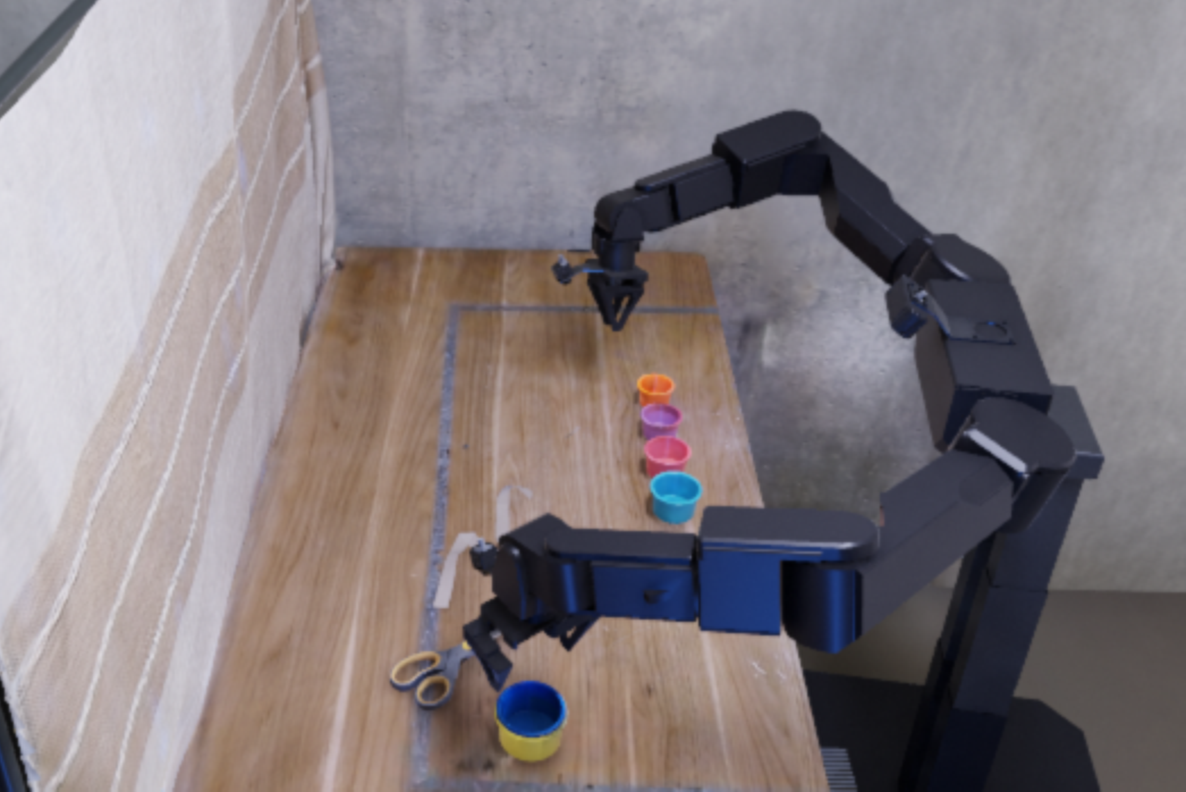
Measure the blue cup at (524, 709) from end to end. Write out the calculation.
Physical span ≈ 7.8 cm
Opposite edges: (497, 709), (564, 709)
Span in the image = 564 - 497 = 67 px
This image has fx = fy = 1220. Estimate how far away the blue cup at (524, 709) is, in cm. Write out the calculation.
Depth = focal length · physical span / span in the image = 1220 · 7.8 / 67 = 142.0 cm
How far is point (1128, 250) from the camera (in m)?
2.393
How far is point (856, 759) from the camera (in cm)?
214.5
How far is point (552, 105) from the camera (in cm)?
227.3
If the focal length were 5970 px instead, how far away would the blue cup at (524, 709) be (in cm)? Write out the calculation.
Depth = focal length · physical span / span in the image = 5970 · 7.8 / 67 = 695.0 cm
